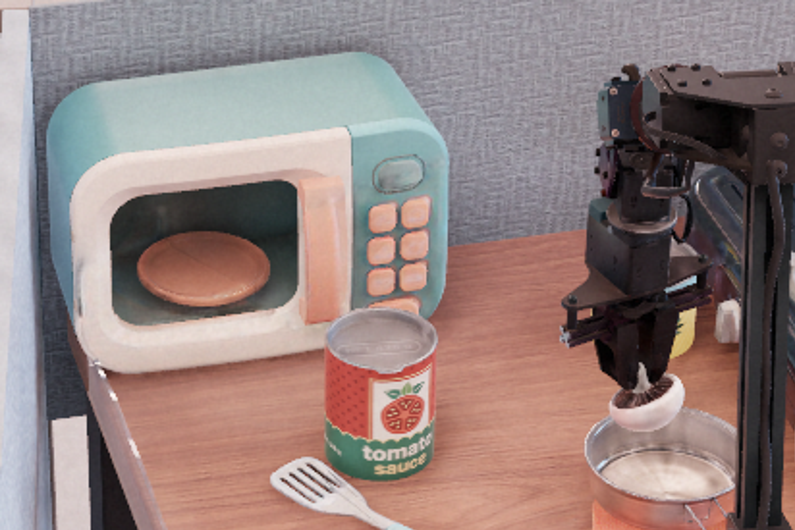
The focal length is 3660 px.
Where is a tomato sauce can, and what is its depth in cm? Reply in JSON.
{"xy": [357, 417], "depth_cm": 213.2}
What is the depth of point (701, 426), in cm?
216.9
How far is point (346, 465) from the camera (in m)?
2.156
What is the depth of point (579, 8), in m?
2.319
